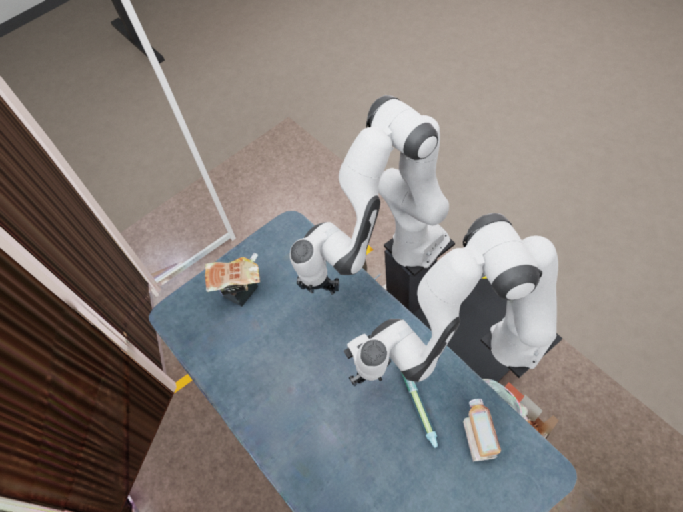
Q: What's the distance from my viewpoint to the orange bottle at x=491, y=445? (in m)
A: ~1.60 meters.
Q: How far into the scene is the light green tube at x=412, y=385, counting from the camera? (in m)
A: ~1.78 meters.
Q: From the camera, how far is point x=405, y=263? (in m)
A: ~2.02 meters.
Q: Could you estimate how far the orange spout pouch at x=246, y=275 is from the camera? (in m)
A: ~1.90 meters.
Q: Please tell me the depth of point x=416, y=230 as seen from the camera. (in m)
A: ~1.85 meters.
